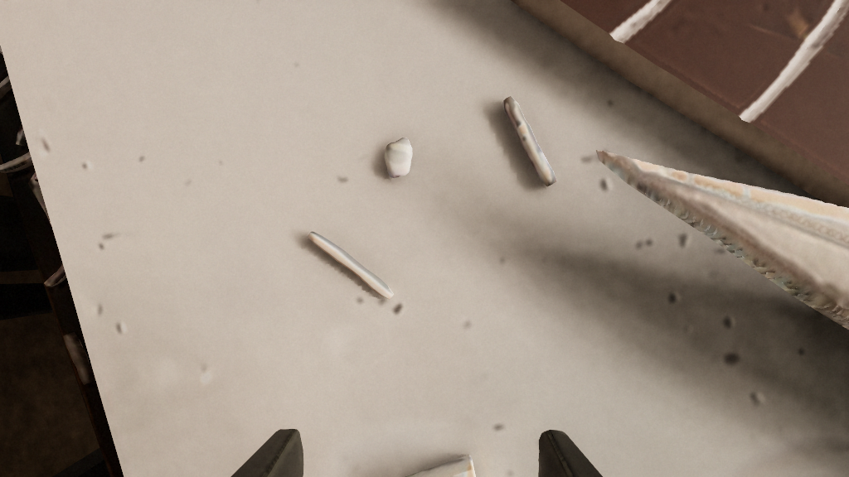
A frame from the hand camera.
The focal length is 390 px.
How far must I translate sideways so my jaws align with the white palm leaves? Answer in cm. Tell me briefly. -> My estimate is 10.6 centimetres to the right.
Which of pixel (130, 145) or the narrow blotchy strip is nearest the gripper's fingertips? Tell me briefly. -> closer: the narrow blotchy strip
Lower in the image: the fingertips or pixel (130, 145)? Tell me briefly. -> In the image, the fingertips appear lower than pixel (130, 145).
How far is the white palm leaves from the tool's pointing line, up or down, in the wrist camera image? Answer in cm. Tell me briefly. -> You need 3.4 centimetres up.
